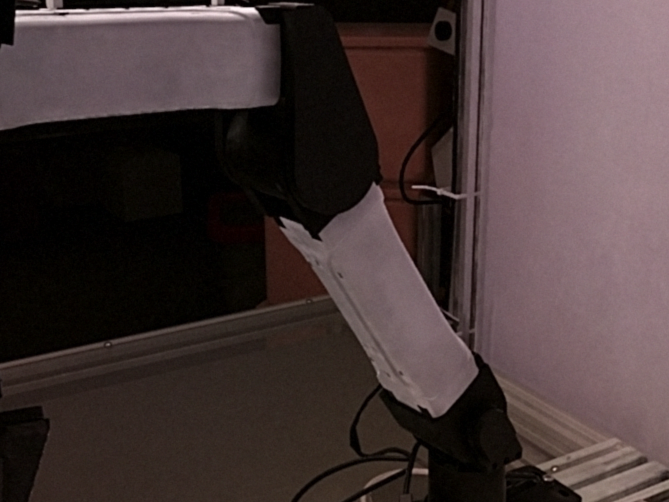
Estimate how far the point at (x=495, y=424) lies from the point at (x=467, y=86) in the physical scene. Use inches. 16.3 inches
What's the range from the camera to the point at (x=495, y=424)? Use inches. 28.0 inches
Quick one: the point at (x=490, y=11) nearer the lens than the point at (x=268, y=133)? No
